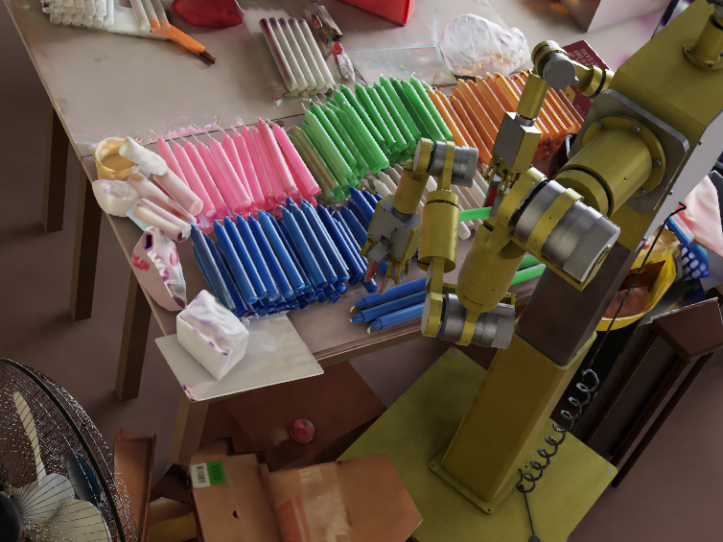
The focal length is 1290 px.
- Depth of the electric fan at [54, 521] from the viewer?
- 1.94 m
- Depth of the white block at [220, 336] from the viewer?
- 2.37 m
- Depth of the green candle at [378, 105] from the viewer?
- 2.90 m
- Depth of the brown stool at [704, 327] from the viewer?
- 2.91 m
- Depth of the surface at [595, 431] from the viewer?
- 3.21 m
